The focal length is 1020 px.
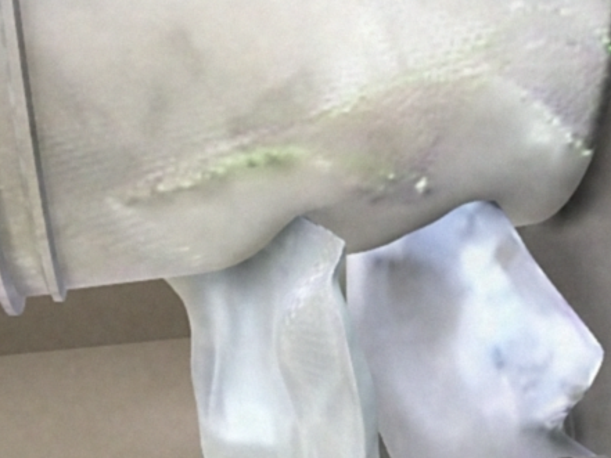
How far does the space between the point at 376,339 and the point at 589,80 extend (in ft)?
0.271

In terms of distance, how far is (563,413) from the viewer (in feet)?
0.768

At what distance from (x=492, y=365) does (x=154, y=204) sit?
8.7 centimetres

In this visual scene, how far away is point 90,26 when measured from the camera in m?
0.200

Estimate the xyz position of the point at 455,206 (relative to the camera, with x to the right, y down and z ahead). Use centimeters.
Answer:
(3.6, -0.5, 24.8)

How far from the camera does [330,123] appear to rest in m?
0.219

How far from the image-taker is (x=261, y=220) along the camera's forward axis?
23.3 cm

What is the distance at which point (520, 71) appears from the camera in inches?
8.88

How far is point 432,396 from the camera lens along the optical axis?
0.819 ft

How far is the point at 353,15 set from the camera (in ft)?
0.693

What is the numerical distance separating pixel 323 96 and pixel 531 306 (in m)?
0.071

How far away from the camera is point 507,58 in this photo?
0.733ft

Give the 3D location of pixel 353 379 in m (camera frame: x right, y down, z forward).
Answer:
(0.008, 0.026, 0.176)

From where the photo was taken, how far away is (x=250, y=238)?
0.239 m

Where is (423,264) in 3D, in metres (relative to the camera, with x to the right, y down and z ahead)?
(0.029, 0.009, 0.253)
